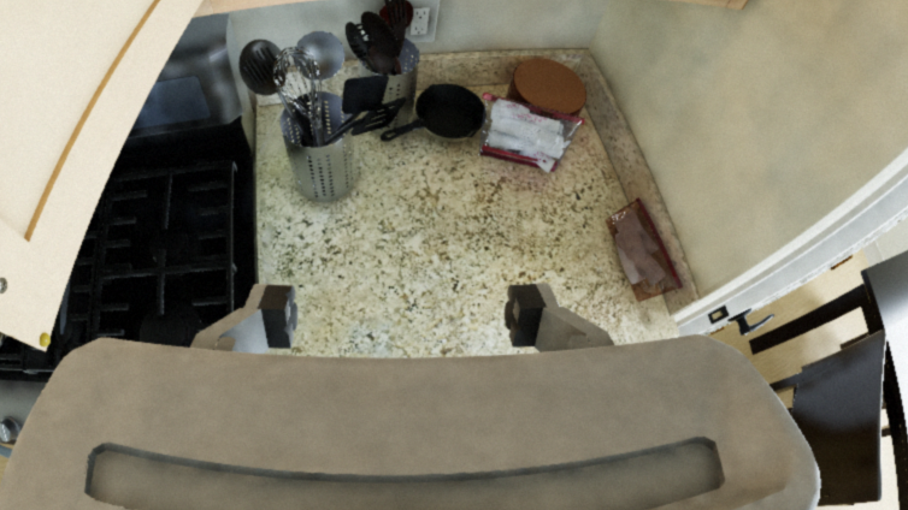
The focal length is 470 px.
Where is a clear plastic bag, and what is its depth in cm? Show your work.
Location: (541, 128)
Endpoints: (481, 123), (568, 146)
Apparent size = sqrt((568 - 481)^2 + (146 - 123)^2) = 90 px
Physical size ≈ 18.0 cm
Distance = focal length * physical size / apparent size = 470 * 18.0 / 90 = 94.0 cm
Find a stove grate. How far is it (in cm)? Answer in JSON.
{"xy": [104, 273], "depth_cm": 73.3}
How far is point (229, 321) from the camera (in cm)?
14.1
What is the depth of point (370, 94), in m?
0.684
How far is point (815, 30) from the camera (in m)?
0.406
